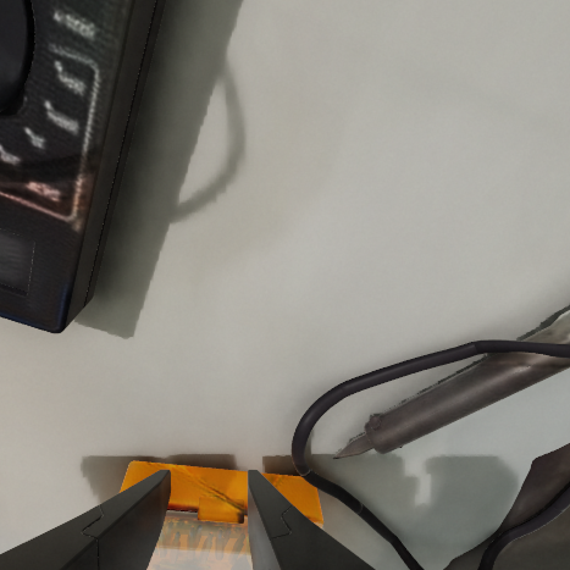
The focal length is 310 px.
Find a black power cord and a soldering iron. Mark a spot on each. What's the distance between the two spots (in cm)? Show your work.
Black power cord: at (299, 446), depth ≈ 11.9 cm
Soldering iron: at (470, 383), depth ≈ 10.7 cm
Offset across the image ≈ 6.3 cm
Depth offset = 11.9 - 10.7 = 1.2 cm
Straight-line distance = √(offset across the image² + depth offset²) = √(6.3² + 1.2²) = 6.4 cm
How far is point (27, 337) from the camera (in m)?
0.113
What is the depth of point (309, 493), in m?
0.139
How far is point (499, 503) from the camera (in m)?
0.157
